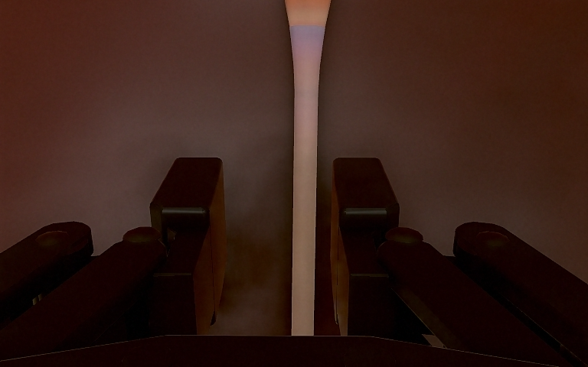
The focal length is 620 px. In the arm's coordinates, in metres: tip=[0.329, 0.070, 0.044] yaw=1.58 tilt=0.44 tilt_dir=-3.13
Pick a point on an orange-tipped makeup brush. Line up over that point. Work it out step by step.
Orange-tipped makeup brush: at (306, 70)
Spot straight below the gripper: (280, 209)
Gap right in the picture ≈ 0.005 m
Gap up in the picture ≈ 0.028 m
Picture right, in the arm's axes = (cos(yaw), sin(yaw)) = (cos(1.58), sin(1.58)) = (-0.009, 1.000)
Picture up, in the arm's axes = (-sin(yaw), cos(yaw)) = (-1.000, -0.009)
Move = gap right × picture right + gap up × picture up = 0.005 × (-0.009, 1.000) + 0.028 × (-1.000, -0.009) = (-0.028, 0.005) m
Target = tip + move = (0.329, 0.070) + (-0.028, 0.005) = (0.301, 0.075) m
Length of the move = √((-0.028)² + 0.005²) = 0.028 m
Already lined up (within 0.02 m)? 0.028 ≥ 0.02, so no
